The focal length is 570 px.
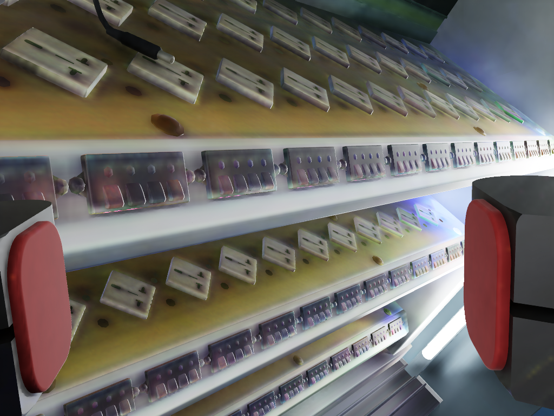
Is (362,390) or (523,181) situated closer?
(523,181)

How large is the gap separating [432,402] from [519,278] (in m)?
1.295

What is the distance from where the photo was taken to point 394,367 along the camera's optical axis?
4.345ft

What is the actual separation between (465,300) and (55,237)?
0.326 feet

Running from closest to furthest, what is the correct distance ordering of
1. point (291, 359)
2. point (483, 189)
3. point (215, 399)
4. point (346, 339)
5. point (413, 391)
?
point (483, 189) → point (215, 399) → point (291, 359) → point (346, 339) → point (413, 391)

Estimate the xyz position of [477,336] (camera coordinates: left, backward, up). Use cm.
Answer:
(-4.5, -12.9, -2.9)

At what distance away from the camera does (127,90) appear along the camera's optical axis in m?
0.317

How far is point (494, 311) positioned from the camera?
114 mm

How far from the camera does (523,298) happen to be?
10.9 centimetres

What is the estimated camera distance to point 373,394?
1.211 m

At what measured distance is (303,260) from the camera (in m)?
0.726

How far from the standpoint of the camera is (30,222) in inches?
4.93

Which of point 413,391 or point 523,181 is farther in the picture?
point 413,391

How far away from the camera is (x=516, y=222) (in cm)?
10.7

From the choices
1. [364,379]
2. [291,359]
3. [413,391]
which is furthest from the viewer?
[413,391]

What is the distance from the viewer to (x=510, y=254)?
11.1 cm

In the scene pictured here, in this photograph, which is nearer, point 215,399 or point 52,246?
point 52,246

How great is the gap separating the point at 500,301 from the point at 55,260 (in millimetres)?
98

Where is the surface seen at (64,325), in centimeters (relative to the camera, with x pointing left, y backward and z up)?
(5.1, -13.7, -2.8)

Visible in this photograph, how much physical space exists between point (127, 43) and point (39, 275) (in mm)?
254

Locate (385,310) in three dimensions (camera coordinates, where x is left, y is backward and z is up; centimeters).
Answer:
(-22.6, -119.5, -21.3)

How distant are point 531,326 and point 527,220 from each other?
0.021 m
